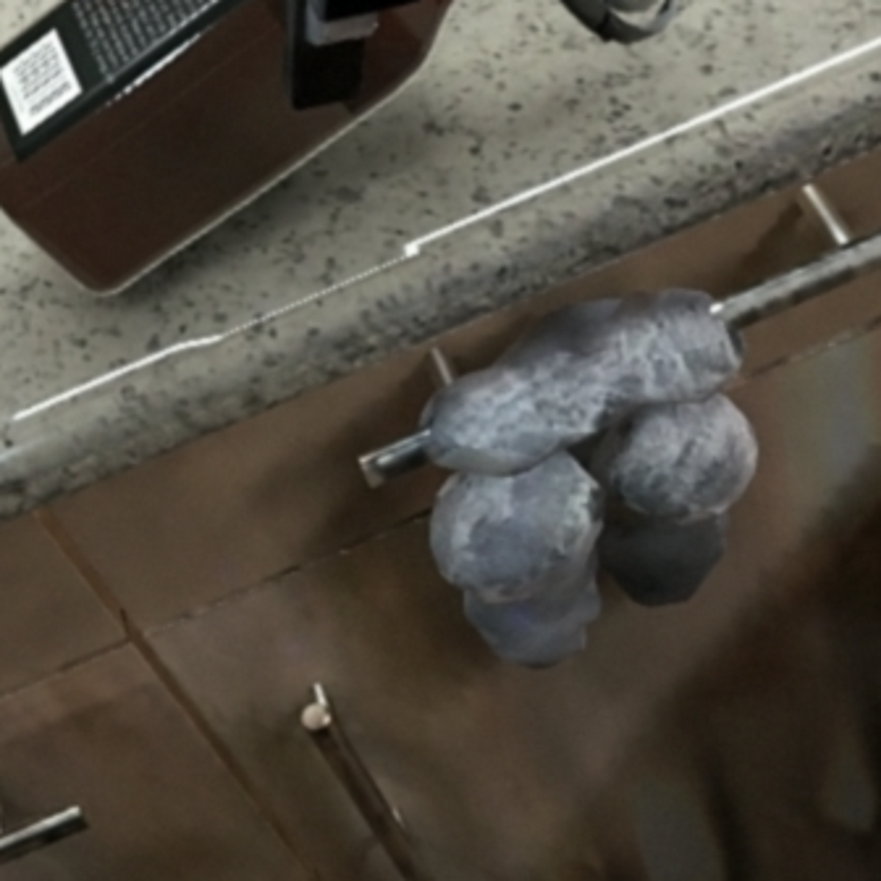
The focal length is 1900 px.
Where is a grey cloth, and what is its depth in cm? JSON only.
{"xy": [638, 489], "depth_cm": 63.3}
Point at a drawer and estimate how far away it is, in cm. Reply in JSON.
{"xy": [127, 795], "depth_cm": 80.7}
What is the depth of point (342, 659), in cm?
76.9
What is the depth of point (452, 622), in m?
0.769
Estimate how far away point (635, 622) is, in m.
0.807
